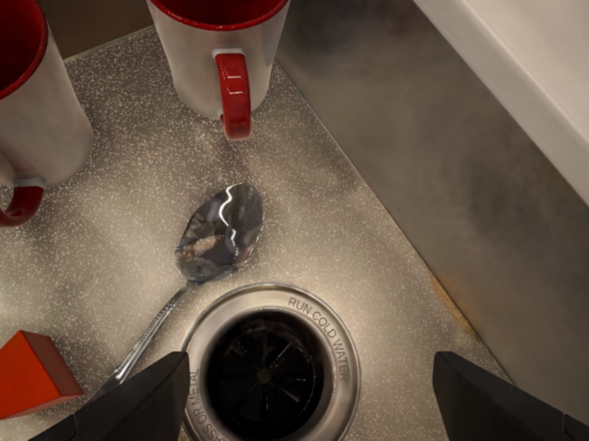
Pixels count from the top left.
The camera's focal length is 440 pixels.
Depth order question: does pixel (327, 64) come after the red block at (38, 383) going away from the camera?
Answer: Yep
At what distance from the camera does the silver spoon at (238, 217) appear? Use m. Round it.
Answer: 0.31 meters
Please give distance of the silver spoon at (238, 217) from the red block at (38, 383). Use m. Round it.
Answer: 0.15 meters
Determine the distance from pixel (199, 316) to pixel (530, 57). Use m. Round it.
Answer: 0.24 meters
